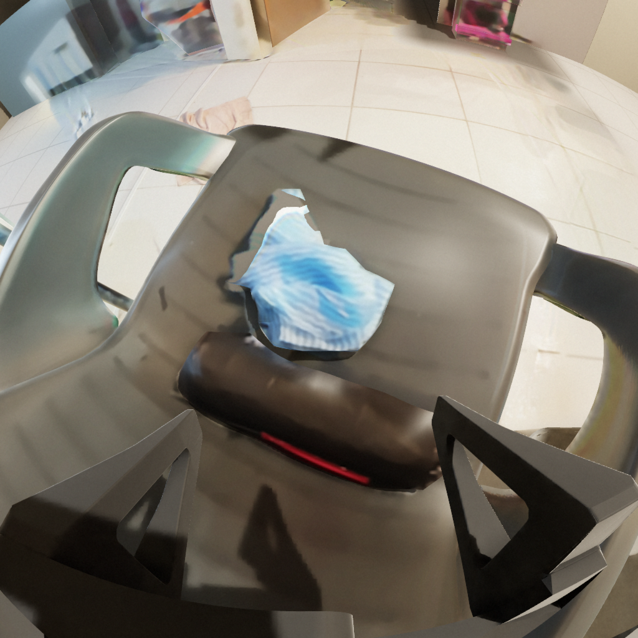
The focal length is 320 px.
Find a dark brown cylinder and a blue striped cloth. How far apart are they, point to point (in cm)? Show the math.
Dark brown cylinder: pixel (404, 449), depth ≈ 22.6 cm
Blue striped cloth: pixel (332, 303), depth ≈ 26.6 cm
Difference across the image ≈ 12.4 cm
Depth difference = 26.6 − 22.6 = 4.0 cm
Distance = √(difference across the image² + depth difference²) = √(12.4² + 4.0²) = 13.0 cm
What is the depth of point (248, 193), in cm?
32.1
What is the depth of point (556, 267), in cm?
26.5
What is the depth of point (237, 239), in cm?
30.1
